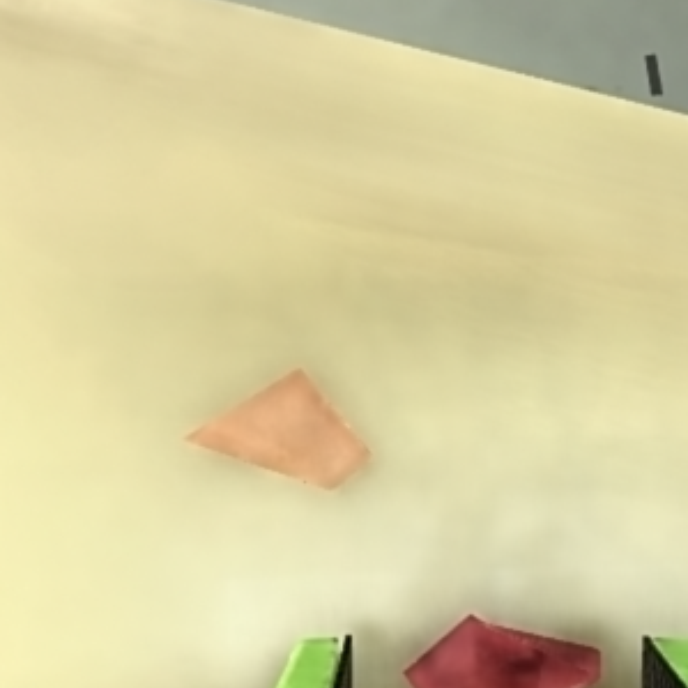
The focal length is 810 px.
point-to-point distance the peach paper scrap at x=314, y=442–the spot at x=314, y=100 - 0.073 metres
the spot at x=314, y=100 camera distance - 0.183 metres
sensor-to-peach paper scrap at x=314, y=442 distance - 0.161 metres
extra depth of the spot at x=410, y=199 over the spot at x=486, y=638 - 0.030 metres
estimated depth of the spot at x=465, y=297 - 0.166 metres
